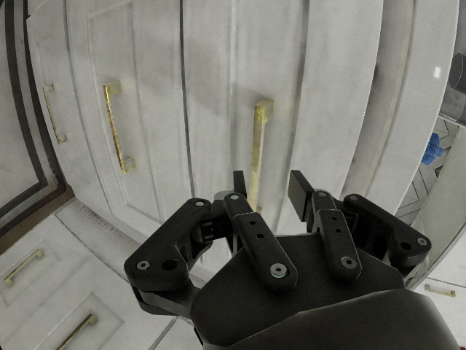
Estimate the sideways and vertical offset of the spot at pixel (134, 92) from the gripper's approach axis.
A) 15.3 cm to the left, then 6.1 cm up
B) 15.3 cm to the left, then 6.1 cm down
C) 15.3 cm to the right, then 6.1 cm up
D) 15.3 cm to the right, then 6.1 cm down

A) 15.3 cm to the left, then 6.1 cm up

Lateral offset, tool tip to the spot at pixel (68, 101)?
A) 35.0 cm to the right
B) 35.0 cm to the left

B) 35.0 cm to the left

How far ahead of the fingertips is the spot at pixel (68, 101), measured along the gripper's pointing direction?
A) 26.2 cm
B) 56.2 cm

A) 26.2 cm

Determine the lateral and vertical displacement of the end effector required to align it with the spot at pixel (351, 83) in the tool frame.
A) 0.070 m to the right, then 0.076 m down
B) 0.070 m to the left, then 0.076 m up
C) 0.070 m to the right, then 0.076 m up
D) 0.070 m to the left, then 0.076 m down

C) 0.070 m to the right, then 0.076 m up

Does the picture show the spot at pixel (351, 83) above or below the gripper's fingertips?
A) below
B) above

B) above

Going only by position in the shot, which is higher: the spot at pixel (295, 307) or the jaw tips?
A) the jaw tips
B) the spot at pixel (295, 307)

A) the jaw tips

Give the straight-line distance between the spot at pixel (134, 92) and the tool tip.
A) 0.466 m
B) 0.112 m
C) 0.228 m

C) 0.228 m

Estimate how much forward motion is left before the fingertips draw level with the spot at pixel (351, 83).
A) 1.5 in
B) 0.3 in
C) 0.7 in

C) 0.7 in

